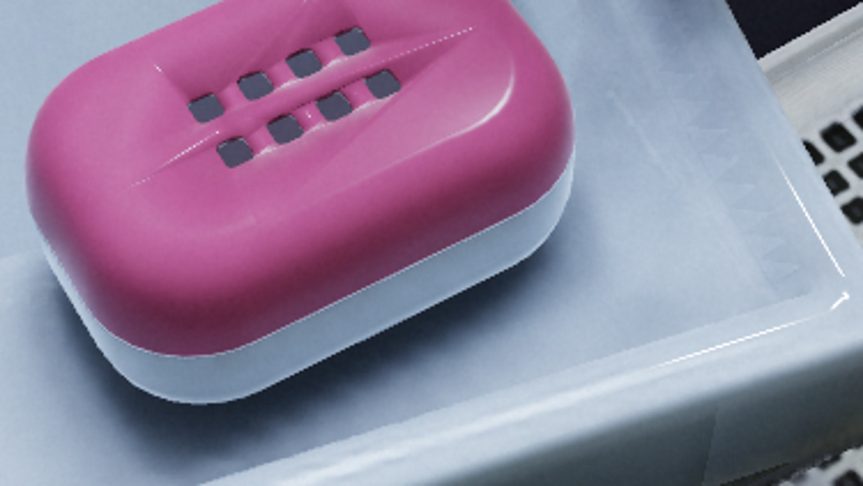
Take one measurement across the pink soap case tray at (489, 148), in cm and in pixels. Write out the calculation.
Physical span ≈ 11.4 cm
Opposite edges: (56, 257), (528, 27)
Span in the image = sqrt((528 - 56)^2 + (257 - 27)^2) = 525 px
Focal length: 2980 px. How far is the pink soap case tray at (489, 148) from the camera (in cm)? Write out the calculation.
Depth = focal length * physical span / span in the image = 2980 * 11.4 / 525 = 64.7 cm
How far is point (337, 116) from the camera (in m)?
0.702
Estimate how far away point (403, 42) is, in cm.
65.6
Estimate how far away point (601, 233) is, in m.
0.682
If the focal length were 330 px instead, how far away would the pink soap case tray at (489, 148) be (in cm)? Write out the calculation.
Depth = focal length * physical span / span in the image = 330 * 11.4 / 525 = 7.2 cm
